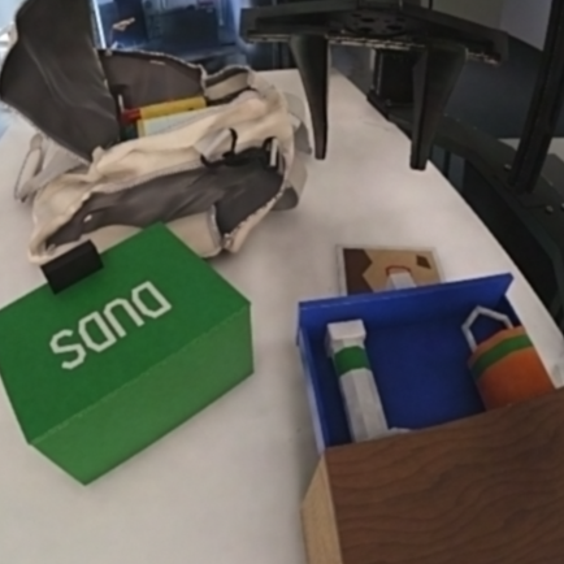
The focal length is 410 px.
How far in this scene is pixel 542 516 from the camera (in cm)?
13.2

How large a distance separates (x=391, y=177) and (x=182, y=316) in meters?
0.389

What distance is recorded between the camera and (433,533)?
13.3 cm

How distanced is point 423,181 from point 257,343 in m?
0.338

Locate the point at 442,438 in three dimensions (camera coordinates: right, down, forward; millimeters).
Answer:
(70, 67, 160)

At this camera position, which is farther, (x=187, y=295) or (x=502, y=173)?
(x=502, y=173)

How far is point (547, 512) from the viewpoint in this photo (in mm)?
133

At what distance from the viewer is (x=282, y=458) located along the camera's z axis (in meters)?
0.290

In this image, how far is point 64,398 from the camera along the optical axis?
0.216 m

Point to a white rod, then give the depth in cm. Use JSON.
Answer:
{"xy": [345, 355], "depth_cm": 23.9}

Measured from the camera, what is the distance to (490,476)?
0.482ft

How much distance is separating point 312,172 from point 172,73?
1.100ft

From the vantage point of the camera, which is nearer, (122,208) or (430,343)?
(430,343)

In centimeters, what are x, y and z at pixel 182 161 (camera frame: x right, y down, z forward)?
(-10.4, -12.7, 41.4)

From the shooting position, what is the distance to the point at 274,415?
0.315 meters

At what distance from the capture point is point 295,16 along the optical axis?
0.201 m

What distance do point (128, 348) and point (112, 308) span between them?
3.7cm

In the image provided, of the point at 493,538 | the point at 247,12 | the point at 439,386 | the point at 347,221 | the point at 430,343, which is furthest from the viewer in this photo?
the point at 347,221
